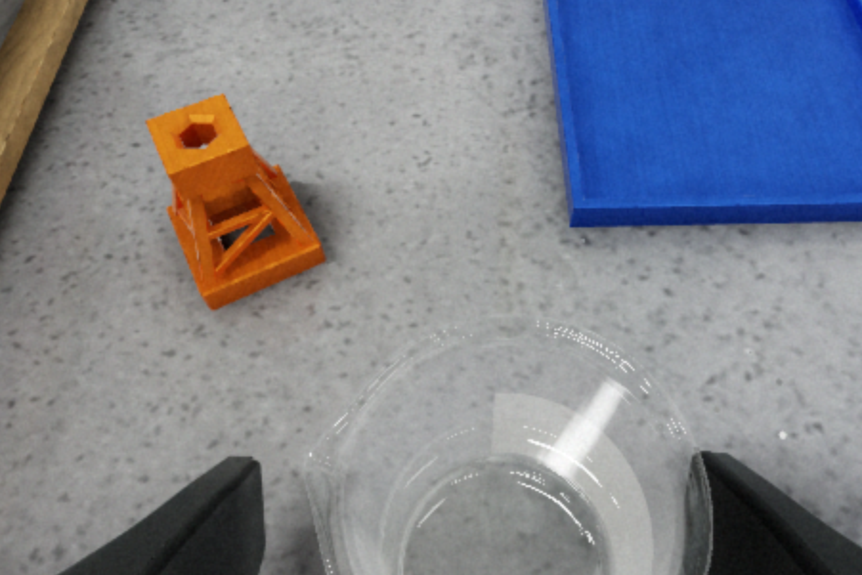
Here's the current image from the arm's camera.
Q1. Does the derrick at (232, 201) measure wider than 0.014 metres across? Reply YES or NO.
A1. YES

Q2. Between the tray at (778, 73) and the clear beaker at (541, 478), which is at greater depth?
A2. tray

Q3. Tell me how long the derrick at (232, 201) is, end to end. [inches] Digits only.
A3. 1.8

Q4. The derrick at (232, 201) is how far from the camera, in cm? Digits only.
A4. 17.4

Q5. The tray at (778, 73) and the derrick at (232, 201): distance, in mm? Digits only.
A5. 161

